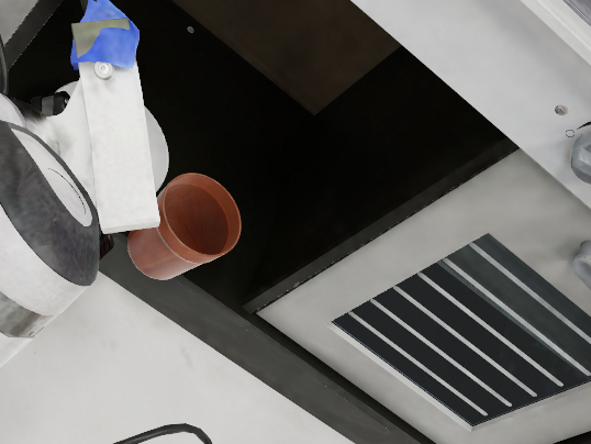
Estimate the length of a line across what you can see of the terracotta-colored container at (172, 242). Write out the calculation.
Physical size ≈ 10.2 cm
Endpoints: (142, 273), (226, 190)
Size in pixels = √((226 − 142)² + (273 − 190)²) = 118 px
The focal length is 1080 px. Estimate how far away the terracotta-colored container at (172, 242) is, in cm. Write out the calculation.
Depth = focal length × physical size ÷ size in pixels = 1080 × 10.2 ÷ 118 = 93.4 cm
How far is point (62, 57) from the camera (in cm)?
97.0
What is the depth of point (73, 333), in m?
0.960
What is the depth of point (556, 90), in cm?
70.1
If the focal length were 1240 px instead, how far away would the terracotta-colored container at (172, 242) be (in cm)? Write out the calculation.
Depth = focal length × physical size ÷ size in pixels = 1240 × 10.2 ÷ 118 = 107.2 cm
